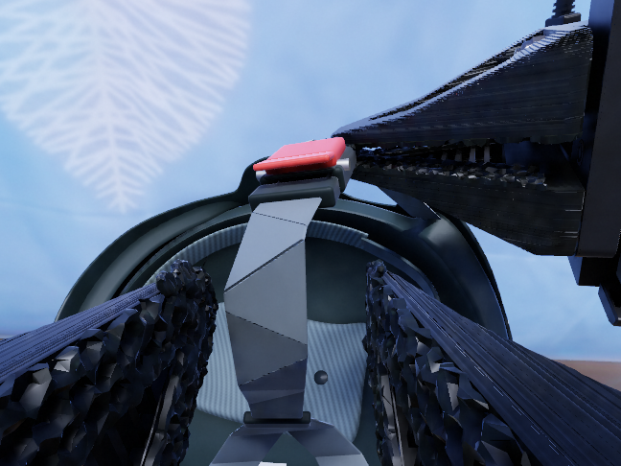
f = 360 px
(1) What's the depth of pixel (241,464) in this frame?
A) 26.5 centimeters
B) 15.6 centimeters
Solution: B
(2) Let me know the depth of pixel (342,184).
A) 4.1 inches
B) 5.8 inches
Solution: A
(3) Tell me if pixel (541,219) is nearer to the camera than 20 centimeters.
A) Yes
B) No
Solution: A
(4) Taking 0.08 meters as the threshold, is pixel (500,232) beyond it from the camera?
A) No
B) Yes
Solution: B
